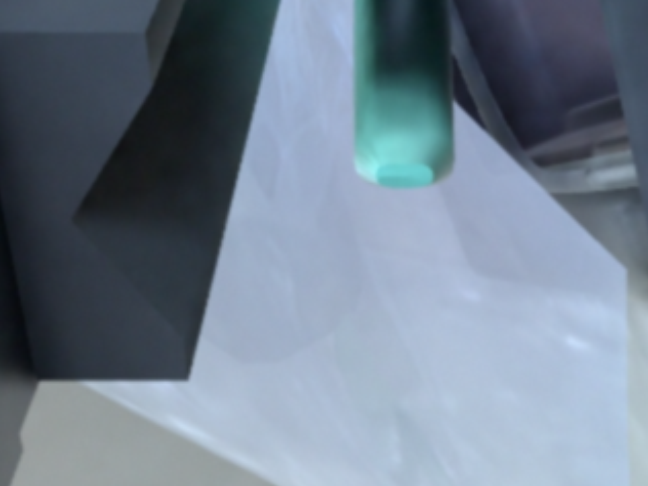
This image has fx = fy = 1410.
camera depth of the surface at (632,261): 22.3 centimeters
the surface at (201,154) depth from viewpoint: 8.1 centimeters
lens-to-surface at (81,300) distance: 6.9 centimeters
direct distance the surface at (148,128)–the surface at (175,337): 1.3 centimeters
